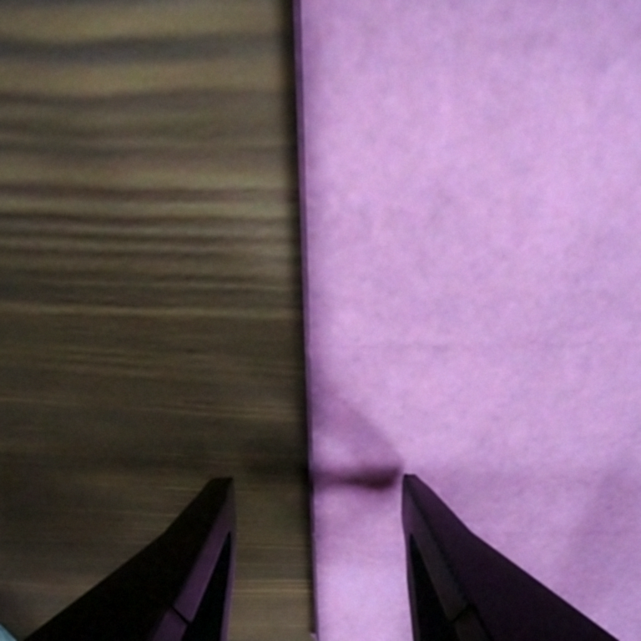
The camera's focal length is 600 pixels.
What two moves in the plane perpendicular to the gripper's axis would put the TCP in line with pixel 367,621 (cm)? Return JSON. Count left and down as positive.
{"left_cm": -1.8, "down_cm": 8.2}

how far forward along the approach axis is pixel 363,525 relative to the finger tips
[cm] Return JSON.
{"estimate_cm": 1.3}

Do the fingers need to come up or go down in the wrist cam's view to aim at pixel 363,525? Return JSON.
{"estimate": "down"}

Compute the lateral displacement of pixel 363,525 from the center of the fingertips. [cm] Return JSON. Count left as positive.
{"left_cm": -1.3}

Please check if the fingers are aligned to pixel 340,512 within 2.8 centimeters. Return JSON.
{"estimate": true}

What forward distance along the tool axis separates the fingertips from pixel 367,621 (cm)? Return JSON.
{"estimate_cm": 3.0}

